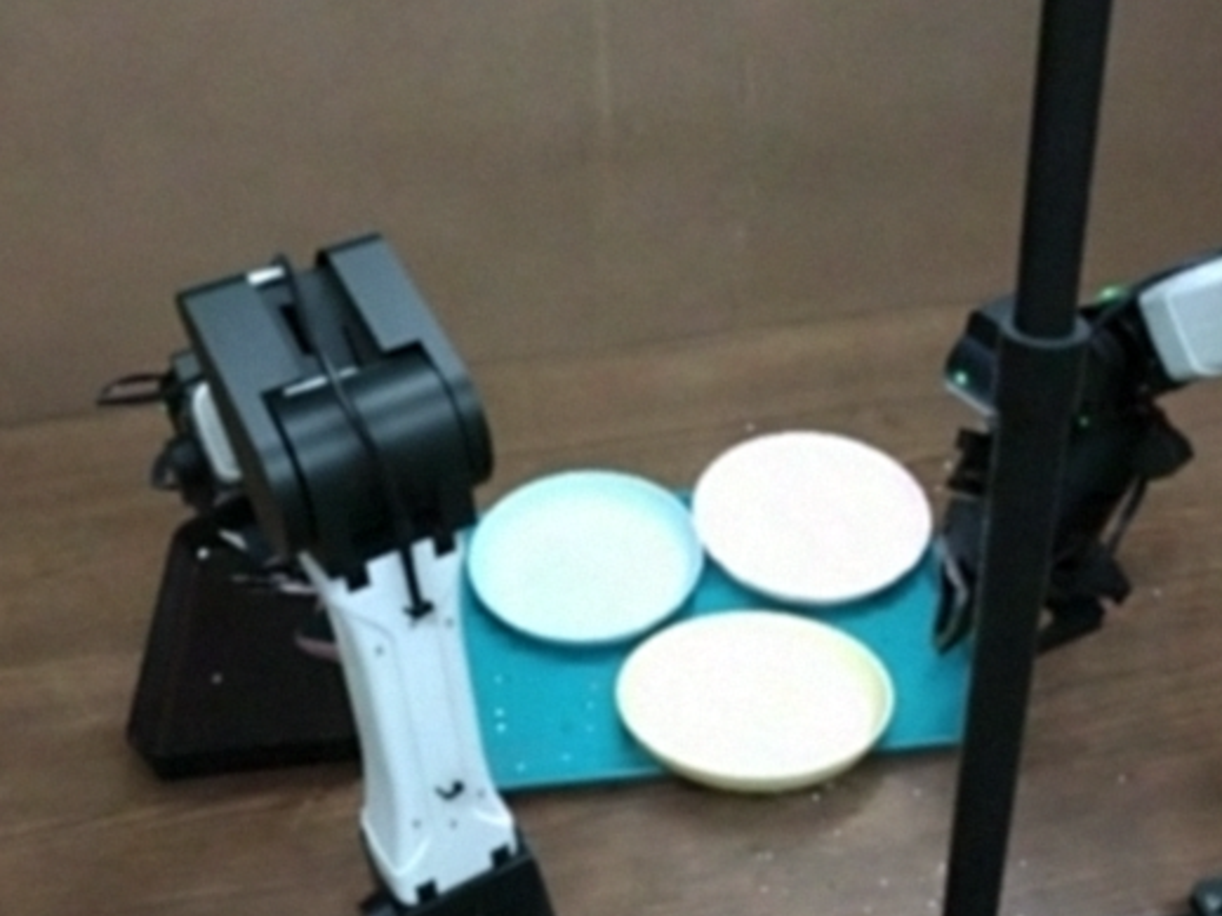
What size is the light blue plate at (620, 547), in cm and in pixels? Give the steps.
Real span ~ 18.4 cm
Opposite edges: (468, 560), (701, 560)
Span in the image = 701 - 468 = 233 px
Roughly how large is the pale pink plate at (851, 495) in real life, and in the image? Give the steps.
Real span ~ 18.4 cm
Opposite edges: (694, 519), (929, 519)
Span in the image = 929 - 694 = 235 px
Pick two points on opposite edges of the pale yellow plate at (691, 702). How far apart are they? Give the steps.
Real span ~ 18.3 cm
Opposite edges: (619, 701), (891, 701)
Span in the image = 891 - 619 = 272 px
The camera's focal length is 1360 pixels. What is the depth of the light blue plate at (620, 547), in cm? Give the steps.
Distance = focal length * real span / span in the image = 1360 * 18.4 / 233 = 107.4 cm
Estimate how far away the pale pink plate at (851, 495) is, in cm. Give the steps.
Distance = focal length * real span / span in the image = 1360 * 18.4 / 235 = 106.5 cm
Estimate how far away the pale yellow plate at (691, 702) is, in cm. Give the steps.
Distance = focal length * real span / span in the image = 1360 * 18.3 / 272 = 91.5 cm
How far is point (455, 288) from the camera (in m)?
1.342
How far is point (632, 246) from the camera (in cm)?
133.9
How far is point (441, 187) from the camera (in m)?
1.285
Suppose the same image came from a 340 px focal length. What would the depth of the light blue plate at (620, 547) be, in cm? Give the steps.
Distance = focal length * real span / span in the image = 340 * 18.4 / 233 = 26.8 cm
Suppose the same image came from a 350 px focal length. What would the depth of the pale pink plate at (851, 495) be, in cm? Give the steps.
Distance = focal length * real span / span in the image = 350 * 18.4 / 235 = 27.4 cm
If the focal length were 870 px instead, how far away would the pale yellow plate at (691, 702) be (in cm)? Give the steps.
Distance = focal length * real span / span in the image = 870 * 18.3 / 272 = 58.5 cm
